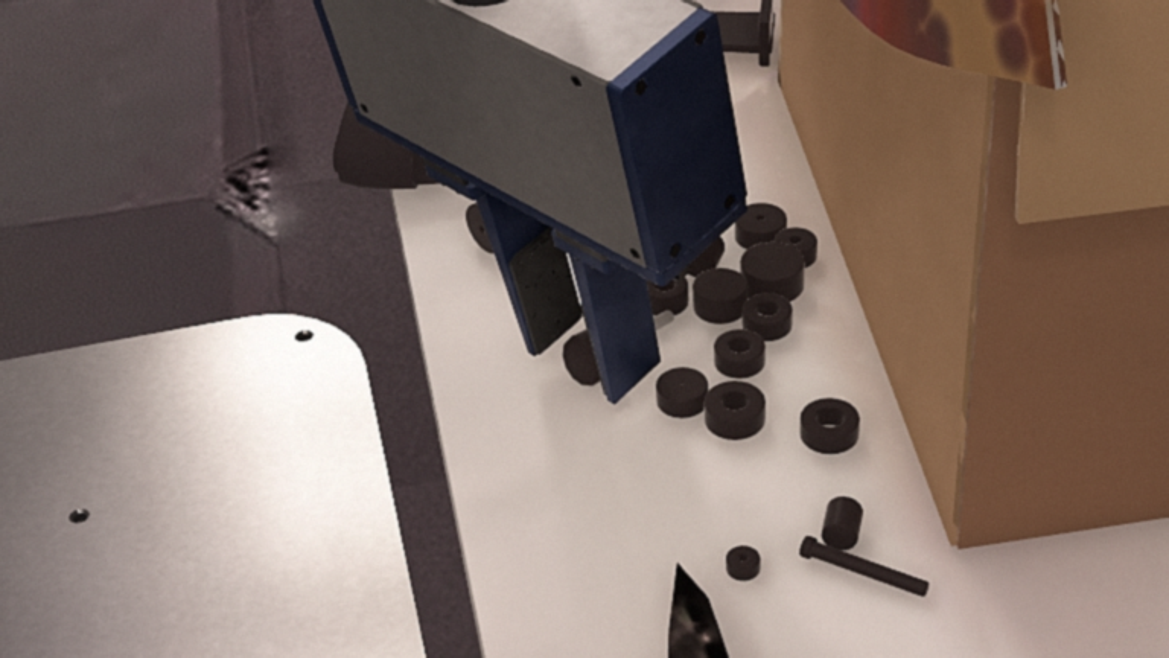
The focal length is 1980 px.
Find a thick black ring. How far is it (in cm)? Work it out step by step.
Position in the image: (774, 325)
Opposite edges: (741, 317), (793, 317)
Size in the image = 793 - 741 = 52 px
Actual size ≈ 2.0 cm
Distance = focal length · actual size / size in the image = 1980 · 2.0 / 52 = 76.2 cm
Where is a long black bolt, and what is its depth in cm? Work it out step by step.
Position in the image: (847, 562)
Opposite edges: (800, 544), (928, 587)
Size in the image = √((928 - 800)² + (587 - 544)²) = 135 px
Actual size ≈ 4.6 cm
Distance = focal length · actual size / size in the image = 1980 · 4.6 / 135 = 67.5 cm
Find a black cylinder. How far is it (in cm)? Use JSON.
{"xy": [848, 509], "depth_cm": 68.6}
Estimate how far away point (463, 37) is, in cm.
62.1
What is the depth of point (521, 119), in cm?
62.9
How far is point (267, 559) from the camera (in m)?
1.19
